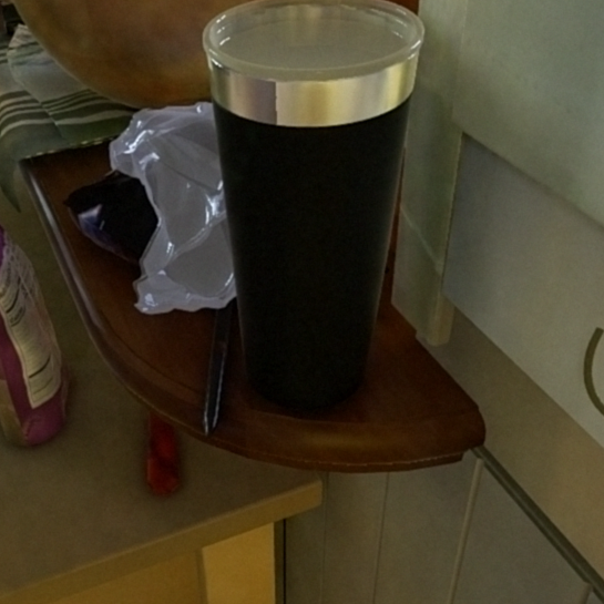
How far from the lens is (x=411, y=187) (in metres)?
0.408

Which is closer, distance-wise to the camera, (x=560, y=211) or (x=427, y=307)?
(x=560, y=211)

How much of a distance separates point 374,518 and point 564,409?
0.833 feet

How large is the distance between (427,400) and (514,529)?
2.88 inches

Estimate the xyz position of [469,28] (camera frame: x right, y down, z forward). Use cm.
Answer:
(6.1, -10.2, 31.5)

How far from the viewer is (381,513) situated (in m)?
0.562

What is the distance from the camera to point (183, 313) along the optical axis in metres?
0.480

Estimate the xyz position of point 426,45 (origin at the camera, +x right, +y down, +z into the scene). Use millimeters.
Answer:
(53, -111, 364)

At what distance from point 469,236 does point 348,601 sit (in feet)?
1.318

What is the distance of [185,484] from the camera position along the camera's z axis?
570 mm

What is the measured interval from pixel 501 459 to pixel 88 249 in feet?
0.934

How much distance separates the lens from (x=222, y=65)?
0.311 m

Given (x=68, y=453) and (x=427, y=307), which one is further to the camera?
(x=68, y=453)

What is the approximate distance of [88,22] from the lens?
0.544 meters

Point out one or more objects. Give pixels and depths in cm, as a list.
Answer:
- food bag (9,351): 54.1 cm
- black tumbler (347,160): 32.3 cm

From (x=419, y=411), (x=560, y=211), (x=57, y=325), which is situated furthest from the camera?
(x=57, y=325)

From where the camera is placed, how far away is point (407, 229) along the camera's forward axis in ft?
1.388

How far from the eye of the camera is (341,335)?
0.389 m
